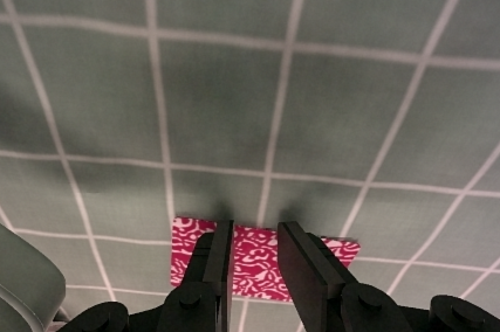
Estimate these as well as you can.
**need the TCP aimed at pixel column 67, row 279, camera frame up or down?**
down

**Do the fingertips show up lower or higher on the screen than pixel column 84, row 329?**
higher

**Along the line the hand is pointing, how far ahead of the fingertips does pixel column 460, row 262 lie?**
approx. 1.6 cm

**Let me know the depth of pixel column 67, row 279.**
approx. 12.9 cm

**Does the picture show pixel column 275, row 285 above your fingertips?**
no

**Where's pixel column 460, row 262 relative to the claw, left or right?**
right

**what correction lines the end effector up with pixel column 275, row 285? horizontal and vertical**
right 1.1 cm, then down 3.8 cm

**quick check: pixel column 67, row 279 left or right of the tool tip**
left

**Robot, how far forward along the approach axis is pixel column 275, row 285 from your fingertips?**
approx. 2.6 cm

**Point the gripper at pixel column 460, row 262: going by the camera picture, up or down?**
down

